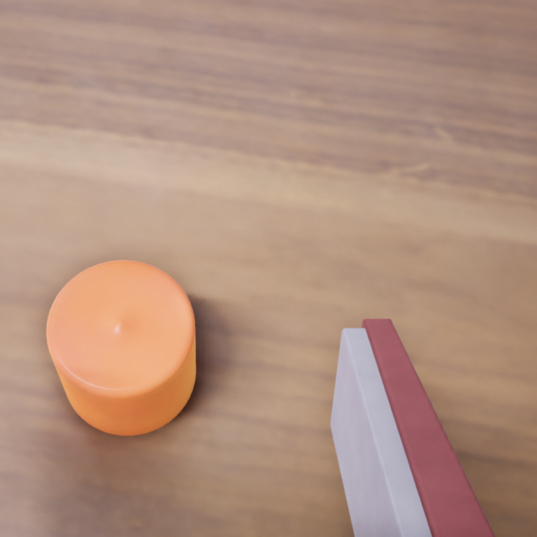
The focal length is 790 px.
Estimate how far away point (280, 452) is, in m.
0.155
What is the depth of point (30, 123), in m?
0.191
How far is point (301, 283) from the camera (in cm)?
17.2
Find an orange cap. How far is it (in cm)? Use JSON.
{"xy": [122, 349], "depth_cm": 13.9}
